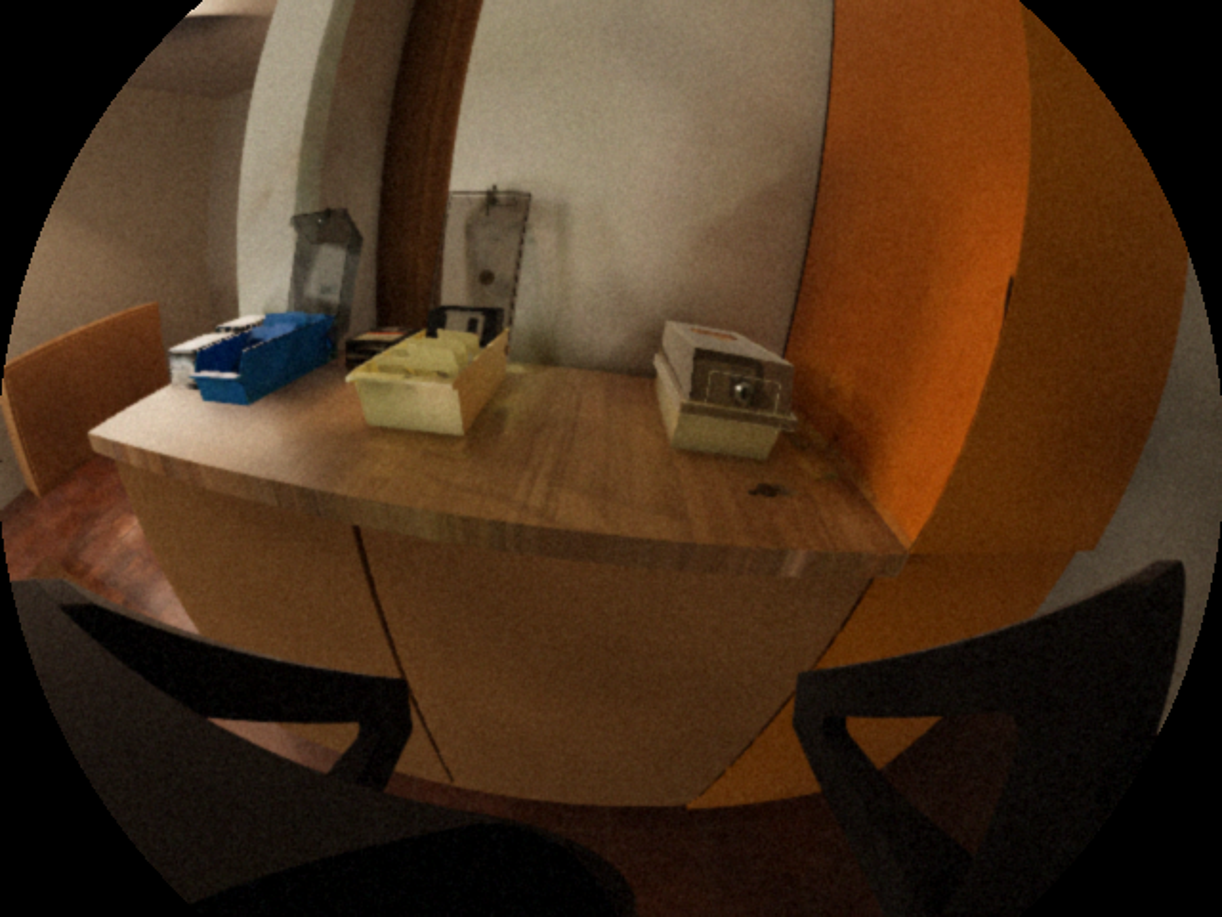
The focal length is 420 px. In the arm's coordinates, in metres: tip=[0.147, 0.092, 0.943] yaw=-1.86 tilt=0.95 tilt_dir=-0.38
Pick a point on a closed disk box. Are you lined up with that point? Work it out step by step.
Closed disk box: pixel (697, 377)
Going straight down, the gripper lands at: (547, 898)
Offset right in the picture ≈ 0.086 m
Offset up in the picture ≈ 0.334 m
Picture right, in the arm's axes = (cos(yaw), sin(yaw)) = (cos(-1.86), sin(-1.86)) = (-0.285, -0.958)
Picture up, in the arm's axes = (-sin(yaw), cos(yaw)) = (0.958, -0.285)
Move = offset right · picture right + offset up · picture up = 0.086 · (-0.285, -0.958) + 0.334 · (0.958, -0.285) = (0.295, -0.178) m
Target = tip + move = (0.147, 0.092) + (0.295, -0.178) = (0.442, -0.086) m
Length of the move = √(0.295² + (-0.178)²) = 0.345 m
Lined up (within 0.02 m)? 0.345 ≥ 0.02, so no
